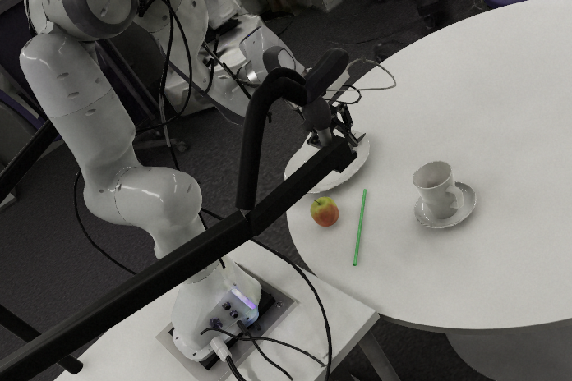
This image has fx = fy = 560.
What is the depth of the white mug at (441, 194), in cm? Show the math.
Physical span: about 12.8 cm
Edges: (426, 163), (452, 215)
Span in the image = sqrt((452 - 426)^2 + (215 - 163)^2) = 58 px
Depth = focal length * physical span / span in the image = 560 * 12.8 / 58 = 123.6 cm
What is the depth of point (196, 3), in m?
0.979
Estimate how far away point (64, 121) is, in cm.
88.4
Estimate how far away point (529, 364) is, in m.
1.747
